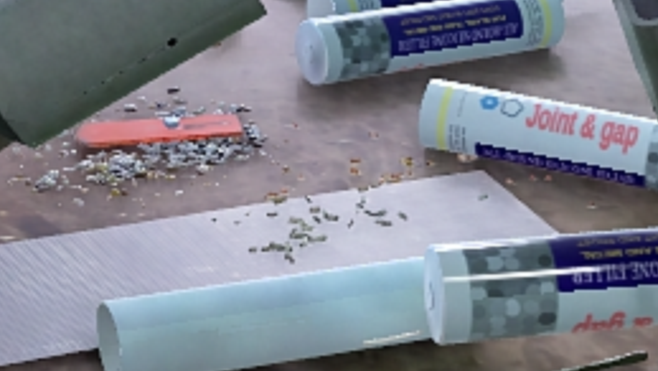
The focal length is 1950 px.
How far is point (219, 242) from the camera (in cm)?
120.6
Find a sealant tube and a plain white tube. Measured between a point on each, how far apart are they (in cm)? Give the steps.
Sealant tube: at (506, 133), depth ≈ 133.1 cm
Plain white tube: at (168, 334), depth ≈ 103.5 cm
Offset across the image ≈ 22.9 cm
Depth offset = 133.1 − 103.5 = 29.6 cm
Distance = √(offset across the image² + depth offset²) = √(22.9² + 29.6²) = 37.4 cm
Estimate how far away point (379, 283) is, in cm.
109.2
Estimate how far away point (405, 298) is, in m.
1.10
